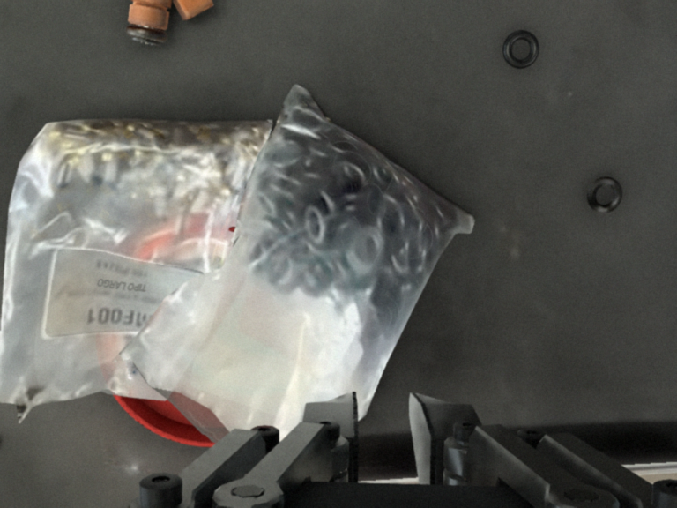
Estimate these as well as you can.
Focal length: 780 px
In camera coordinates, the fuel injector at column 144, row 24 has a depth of 26.7cm.
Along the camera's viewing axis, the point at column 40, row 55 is 28.3cm out.
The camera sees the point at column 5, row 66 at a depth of 28.2cm.
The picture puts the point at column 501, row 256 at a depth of 32.0cm.
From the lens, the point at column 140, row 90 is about 29.0cm away.
